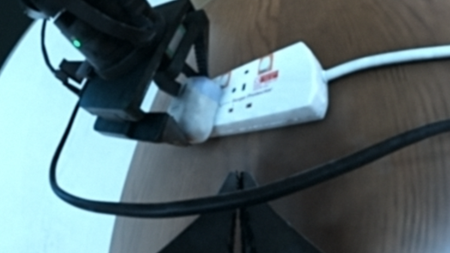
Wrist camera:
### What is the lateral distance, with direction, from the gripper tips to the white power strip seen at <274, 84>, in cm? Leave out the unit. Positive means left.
-2.5

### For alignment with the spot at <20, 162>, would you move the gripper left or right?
left

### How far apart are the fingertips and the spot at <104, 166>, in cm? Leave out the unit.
39.4

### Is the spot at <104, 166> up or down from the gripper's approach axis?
down

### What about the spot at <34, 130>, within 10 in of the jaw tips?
no

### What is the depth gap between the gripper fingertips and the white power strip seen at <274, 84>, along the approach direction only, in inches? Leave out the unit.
3.2

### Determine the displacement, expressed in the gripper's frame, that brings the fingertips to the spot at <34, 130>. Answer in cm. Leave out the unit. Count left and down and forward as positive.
[40.3, 7.4, 12.1]

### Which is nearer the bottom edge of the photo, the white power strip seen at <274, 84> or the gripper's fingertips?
the gripper's fingertips

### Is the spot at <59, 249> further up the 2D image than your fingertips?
no

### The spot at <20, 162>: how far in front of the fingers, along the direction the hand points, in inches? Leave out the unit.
2.5

